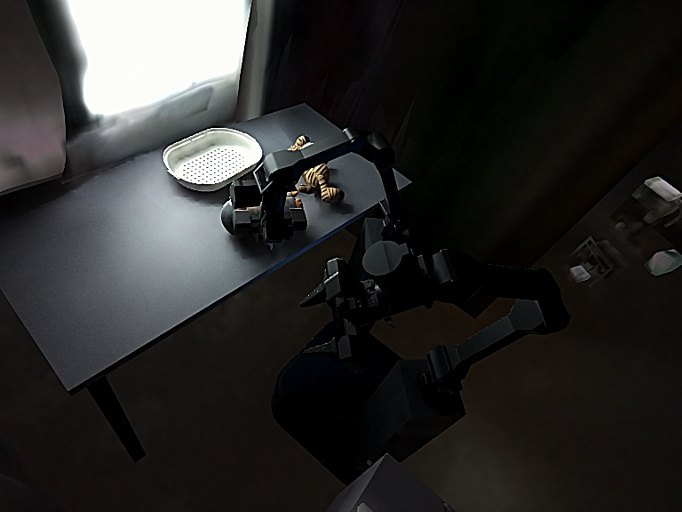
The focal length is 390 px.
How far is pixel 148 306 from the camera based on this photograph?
2.995 ft

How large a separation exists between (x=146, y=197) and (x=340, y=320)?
80.4cm

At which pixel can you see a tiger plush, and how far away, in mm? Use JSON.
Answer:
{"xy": [321, 175], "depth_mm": 1251}

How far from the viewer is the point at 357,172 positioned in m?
1.436

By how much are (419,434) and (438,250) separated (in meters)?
0.628

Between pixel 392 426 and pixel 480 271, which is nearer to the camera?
pixel 480 271

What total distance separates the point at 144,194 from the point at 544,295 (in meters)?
1.052

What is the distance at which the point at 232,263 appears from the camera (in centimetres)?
104.5

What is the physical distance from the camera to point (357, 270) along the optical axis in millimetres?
1347

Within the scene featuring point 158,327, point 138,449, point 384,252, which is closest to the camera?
point 384,252

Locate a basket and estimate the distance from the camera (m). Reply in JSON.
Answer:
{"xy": [204, 167], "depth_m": 1.255}

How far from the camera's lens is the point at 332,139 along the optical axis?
89.1cm

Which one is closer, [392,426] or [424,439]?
[392,426]

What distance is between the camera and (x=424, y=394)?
924 millimetres

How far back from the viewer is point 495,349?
77.9cm

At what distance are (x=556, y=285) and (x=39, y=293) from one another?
3.424 ft

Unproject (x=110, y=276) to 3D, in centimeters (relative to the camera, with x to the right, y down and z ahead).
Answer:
(-55.1, 5.0, 93.8)

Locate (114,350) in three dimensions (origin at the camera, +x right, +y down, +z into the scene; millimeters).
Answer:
(-478, 200, 831)

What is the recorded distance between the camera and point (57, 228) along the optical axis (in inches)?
38.96
